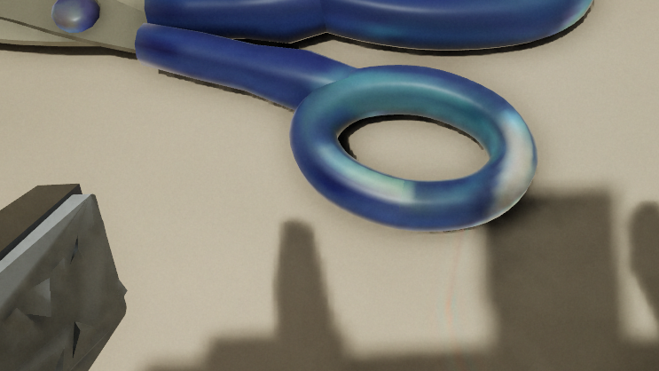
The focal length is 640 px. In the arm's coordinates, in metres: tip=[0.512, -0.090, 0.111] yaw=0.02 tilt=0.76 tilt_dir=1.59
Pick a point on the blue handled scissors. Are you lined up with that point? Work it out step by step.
Blue handled scissors: pixel (543, 4)
Spot straight below the gripper: (418, 328)
Error right in the image ≈ 0.031 m
Error up in the image ≈ 0.068 m
Image right, in the arm's axes = (cos(yaw), sin(yaw)) = (cos(0.02), sin(0.02)) = (1.000, 0.020)
Image up, in the arm's axes = (-sin(yaw), cos(yaw)) = (-0.020, 1.000)
Move = error right × image right + error up × image up = 0.031 × (1.000, 0.020) + 0.068 × (-0.020, 1.000) = (0.030, 0.069) m
Goal = tip + move = (0.512, -0.090) + (0.030, 0.069) = (0.542, -0.021) m
Length of the move = √(0.030² + 0.069²) = 0.075 m
Lined up (within 0.02 m)? 0.075 ≥ 0.02, so no
